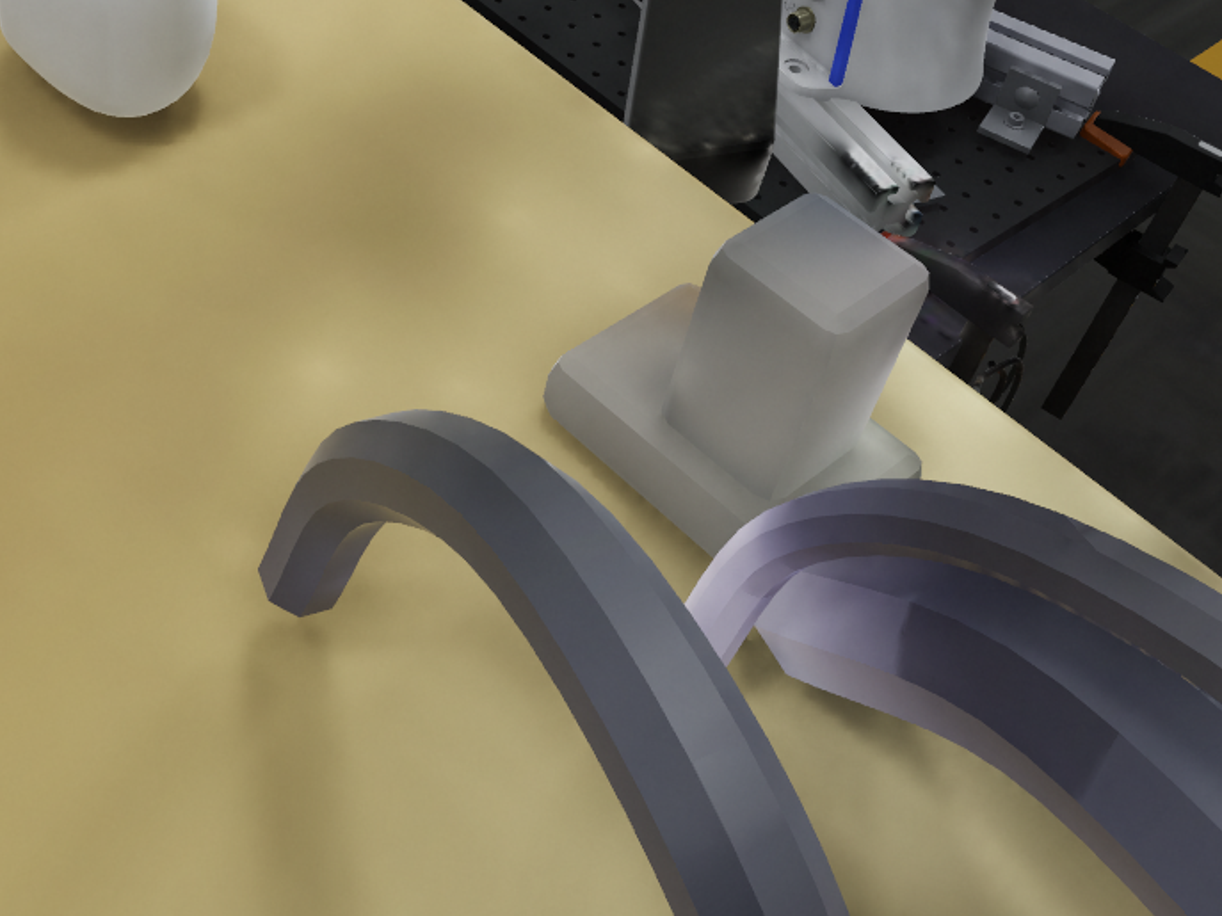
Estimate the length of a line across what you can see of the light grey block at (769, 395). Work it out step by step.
True size ≈ 3.1 cm
Edge pixels: (635, 490), (928, 285)
Size in pixels = sqrt((928 - 635)^2 + (490 - 285)^2) = 358 px
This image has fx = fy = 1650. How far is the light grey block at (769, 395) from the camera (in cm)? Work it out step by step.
Distance from the camera = focal length * true size / size in pixels = 1650 * 3.1 / 358 = 14.3 cm
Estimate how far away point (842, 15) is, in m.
1.047
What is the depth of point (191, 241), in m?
0.161
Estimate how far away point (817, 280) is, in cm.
12.8
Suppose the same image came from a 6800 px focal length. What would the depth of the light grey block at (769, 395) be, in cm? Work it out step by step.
Distance from the camera = focal length * true size / size in pixels = 6800 * 3.1 / 358 = 58.9 cm
